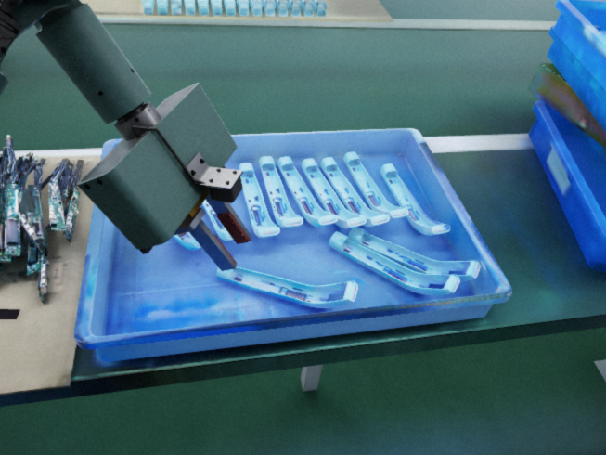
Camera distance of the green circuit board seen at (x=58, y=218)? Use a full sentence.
The range from the camera to the green circuit board seen at (x=58, y=218) is 56.2 cm.

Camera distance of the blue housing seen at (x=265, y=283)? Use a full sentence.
The range from the camera to the blue housing seen at (x=265, y=283) is 57.0 cm.

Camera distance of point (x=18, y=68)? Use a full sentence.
The range from the camera to point (x=18, y=68) is 85.7 cm.

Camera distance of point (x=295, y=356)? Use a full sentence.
The range from the camera to point (x=295, y=356) is 52.1 cm.

